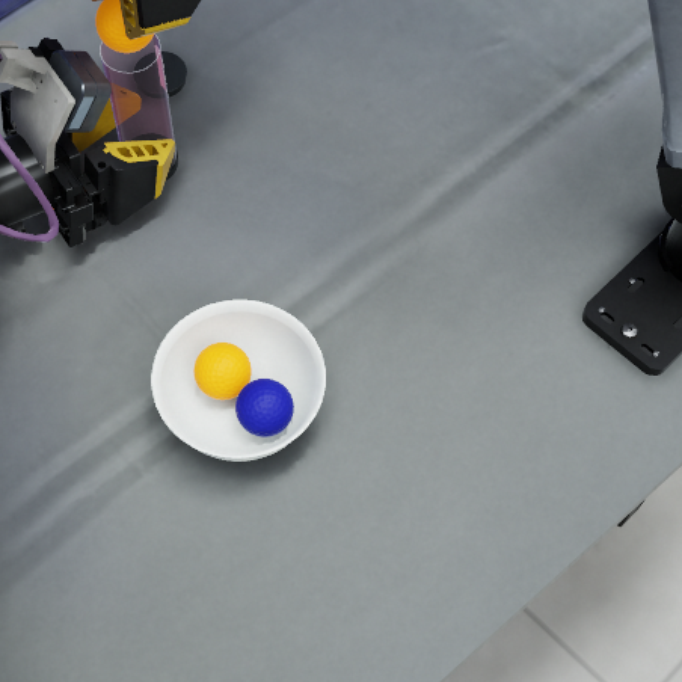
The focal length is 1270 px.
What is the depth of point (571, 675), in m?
1.506
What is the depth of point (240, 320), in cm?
85.4
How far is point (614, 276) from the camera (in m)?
0.897
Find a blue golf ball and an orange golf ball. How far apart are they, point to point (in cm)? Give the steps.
Blue golf ball: at (270, 412), depth: about 81.6 cm
Orange golf ball: at (234, 373), depth: about 82.9 cm
Gap across the image: about 3.4 cm
Depth gap = 82.9 - 81.6 = 1.3 cm
Straight-line distance = sqrt(gap across the image^2 + depth gap^2) = sqrt(3.4^2 + 1.3^2) = 3.6 cm
